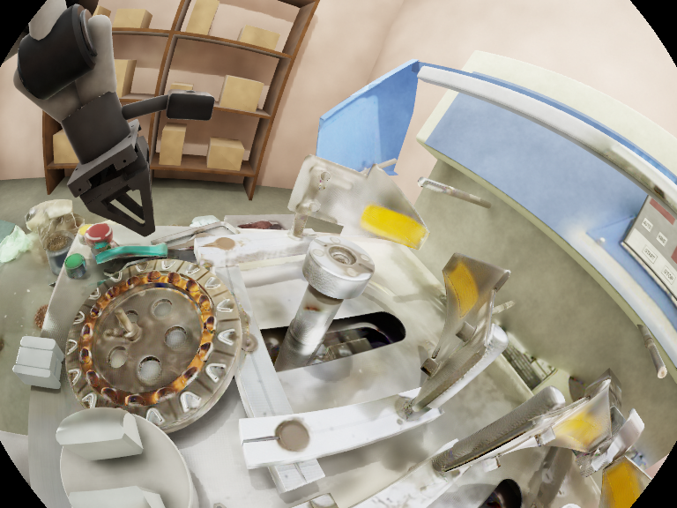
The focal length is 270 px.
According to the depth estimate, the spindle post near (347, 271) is 189 mm from the camera.
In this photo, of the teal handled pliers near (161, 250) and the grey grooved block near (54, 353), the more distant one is the teal handled pliers.
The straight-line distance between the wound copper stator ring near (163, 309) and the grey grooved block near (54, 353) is 117 mm.
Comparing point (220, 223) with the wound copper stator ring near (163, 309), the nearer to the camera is the wound copper stator ring near (163, 309).
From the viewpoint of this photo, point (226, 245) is 259 mm away.
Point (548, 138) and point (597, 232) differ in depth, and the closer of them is point (597, 232).
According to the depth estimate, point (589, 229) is 222 mm from the camera.
